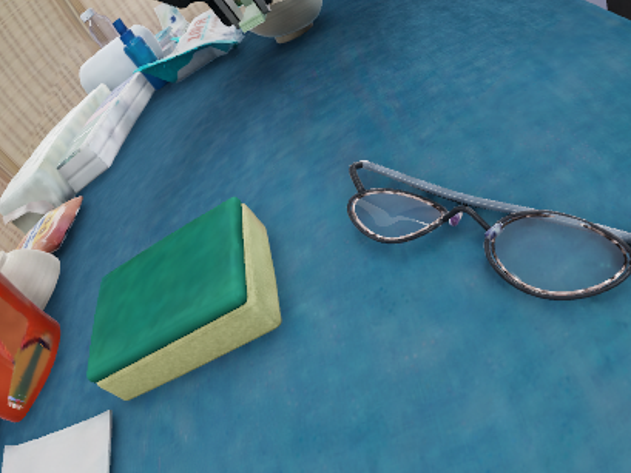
[request] Who is nearer to the camera, the red noodle tub near [5, 367] or the long white tissue pack near [43, 191]?
[reply] red noodle tub
[request] What's the camera's distance to the eyeglasses near [550, 254] in meters? Digits only.
[reply] 0.127
[request] Point [525, 56] is how far from the camera in meters? Digits only.
[reply] 0.217
